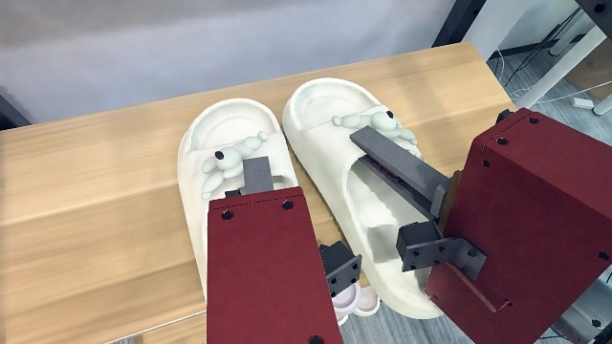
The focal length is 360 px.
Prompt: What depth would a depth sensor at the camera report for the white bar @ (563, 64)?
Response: 50.0 inches

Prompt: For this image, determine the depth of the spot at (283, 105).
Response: 16.7 inches

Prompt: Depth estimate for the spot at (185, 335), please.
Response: 25.0 inches

